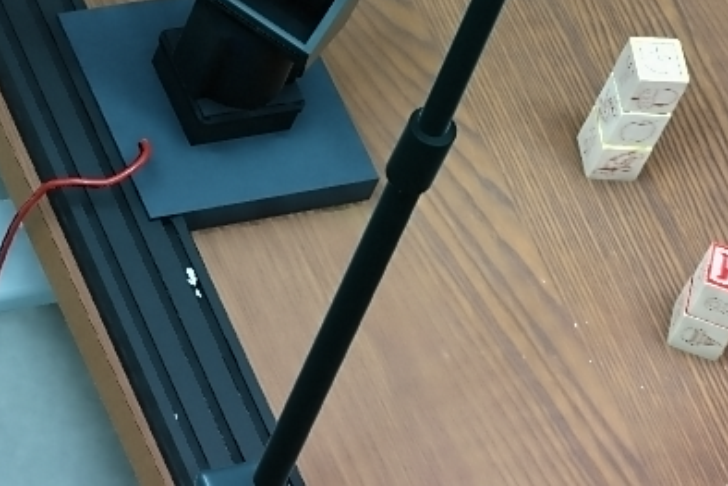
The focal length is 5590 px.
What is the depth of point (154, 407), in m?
2.919
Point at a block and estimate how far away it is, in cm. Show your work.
Position in the image: (619, 128)
Opposite edges: (597, 99), (655, 142)
Size in pixels = sqrt((655 - 597)^2 + (142 - 99)^2) = 72 px
Real size: about 4.1 cm
Distance from the camera = focal length * real size / size in pixels = 5590 * 4.1 / 72 = 318.3 cm
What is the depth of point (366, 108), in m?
3.108
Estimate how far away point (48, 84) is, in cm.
302.5
